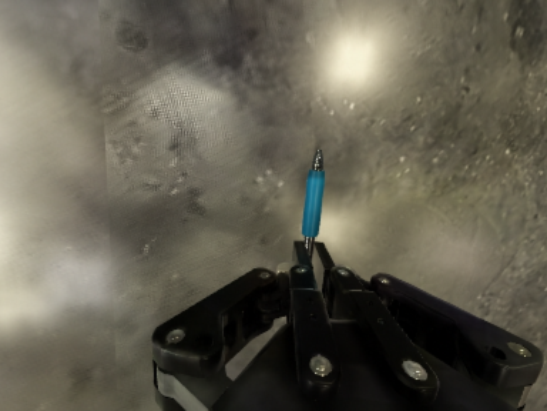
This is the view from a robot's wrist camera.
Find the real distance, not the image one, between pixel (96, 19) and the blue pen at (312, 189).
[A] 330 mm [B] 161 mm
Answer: [B] 161 mm
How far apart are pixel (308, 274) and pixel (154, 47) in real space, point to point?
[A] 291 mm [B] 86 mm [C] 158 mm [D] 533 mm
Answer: [C] 158 mm
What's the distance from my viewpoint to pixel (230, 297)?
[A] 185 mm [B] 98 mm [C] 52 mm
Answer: [B] 98 mm
